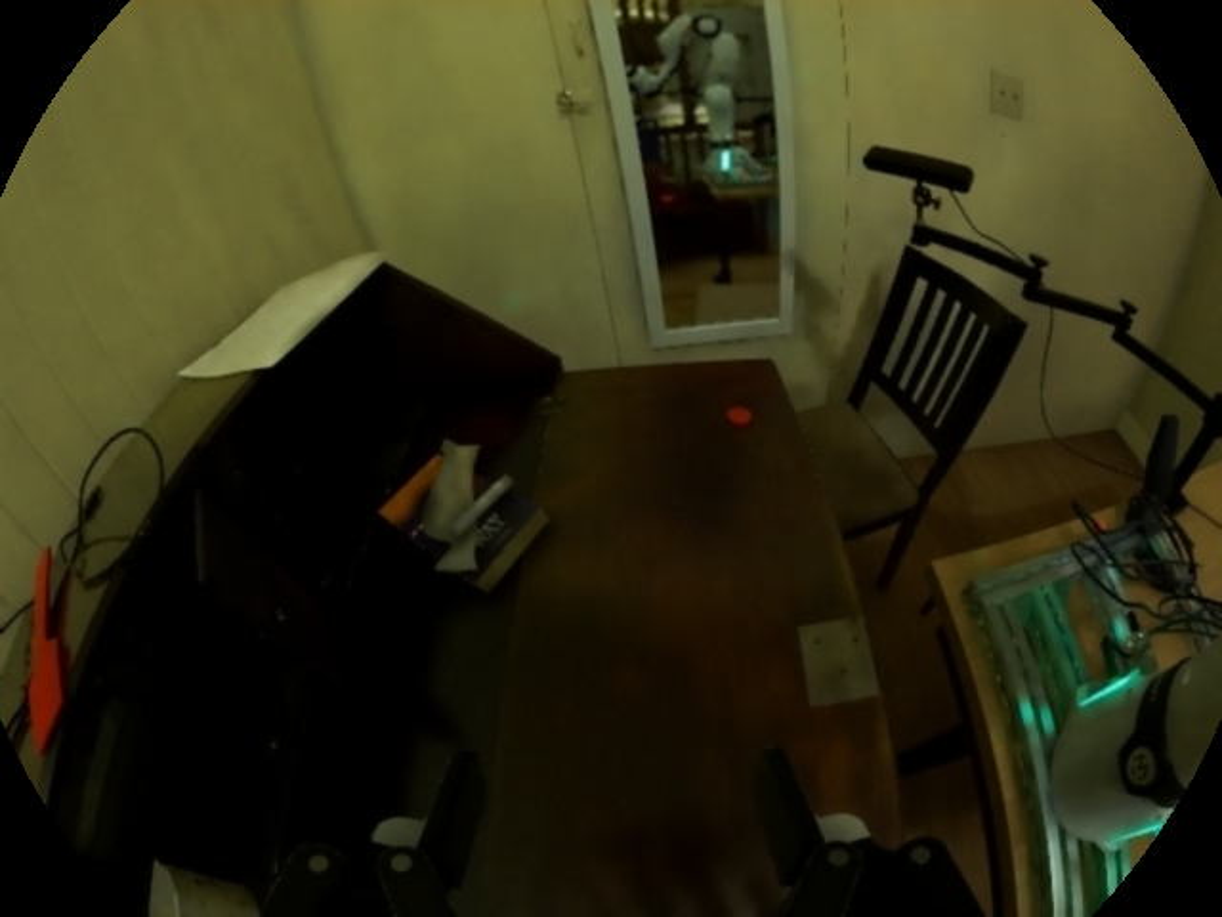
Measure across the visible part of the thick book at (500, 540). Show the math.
Physical size ~ 5.9 cm
Endpoints: (477, 521), (519, 556)
Size in pixels = sqrt((519 - 477)**2 + (556 - 521)**2) = 55 px
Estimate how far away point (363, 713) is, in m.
0.352
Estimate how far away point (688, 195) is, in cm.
87.5
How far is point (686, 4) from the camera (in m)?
0.564
